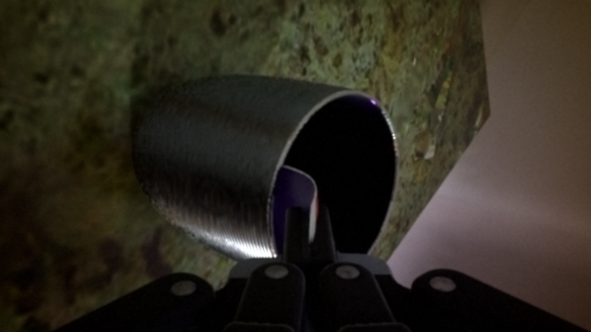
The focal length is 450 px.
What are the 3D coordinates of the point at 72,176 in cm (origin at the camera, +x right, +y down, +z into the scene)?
(-10.2, 0.5, 20.7)

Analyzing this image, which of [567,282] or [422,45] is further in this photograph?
[567,282]

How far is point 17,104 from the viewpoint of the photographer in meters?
0.185

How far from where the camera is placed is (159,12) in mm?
222

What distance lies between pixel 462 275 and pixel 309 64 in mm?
233

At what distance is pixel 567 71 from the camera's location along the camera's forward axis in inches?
59.21

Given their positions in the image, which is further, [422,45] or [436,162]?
[436,162]

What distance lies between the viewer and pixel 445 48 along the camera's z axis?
440mm

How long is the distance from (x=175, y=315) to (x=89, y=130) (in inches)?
5.98

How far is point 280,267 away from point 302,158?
0.481 feet

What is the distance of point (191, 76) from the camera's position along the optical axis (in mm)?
241

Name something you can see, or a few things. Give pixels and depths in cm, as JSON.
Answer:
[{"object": "silver cup", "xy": [215, 159], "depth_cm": 16.3}]

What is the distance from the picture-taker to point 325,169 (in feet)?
0.754

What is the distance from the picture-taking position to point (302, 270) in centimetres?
10.3

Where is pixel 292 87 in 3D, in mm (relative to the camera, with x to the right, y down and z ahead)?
(-1, -30, 170)

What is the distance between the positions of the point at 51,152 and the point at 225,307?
0.145 meters

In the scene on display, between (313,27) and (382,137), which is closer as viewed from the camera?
(382,137)

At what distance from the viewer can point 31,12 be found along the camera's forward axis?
18.3cm
